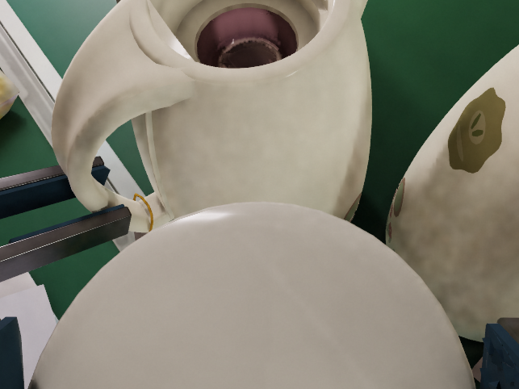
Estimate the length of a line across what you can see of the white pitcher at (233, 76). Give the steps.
Physical size: about 12.9 cm
Opposite edges: (59, 87), (369, 69)
Size in pixels = sqrt((369 - 59)^2 + (87 - 69)^2) = 311 px
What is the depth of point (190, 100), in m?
0.178
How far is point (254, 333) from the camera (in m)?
0.089
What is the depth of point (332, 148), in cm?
21.3
